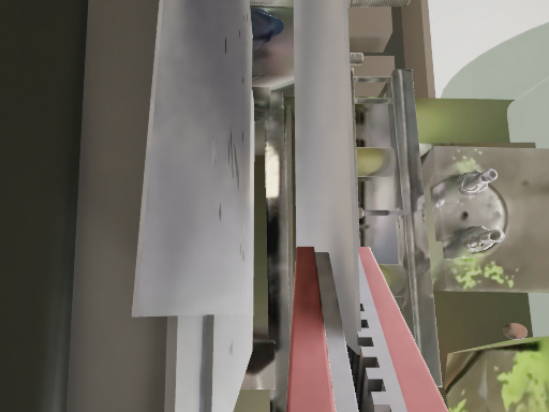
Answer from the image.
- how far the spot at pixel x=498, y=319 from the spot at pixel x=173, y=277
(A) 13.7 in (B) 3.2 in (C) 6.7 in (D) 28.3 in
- D
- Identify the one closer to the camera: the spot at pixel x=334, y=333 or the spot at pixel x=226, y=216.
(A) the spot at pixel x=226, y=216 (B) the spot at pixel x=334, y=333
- B
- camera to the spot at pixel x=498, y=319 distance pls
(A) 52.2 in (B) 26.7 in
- B
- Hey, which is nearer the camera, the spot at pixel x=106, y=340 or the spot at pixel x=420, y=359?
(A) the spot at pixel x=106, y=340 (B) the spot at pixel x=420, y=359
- B
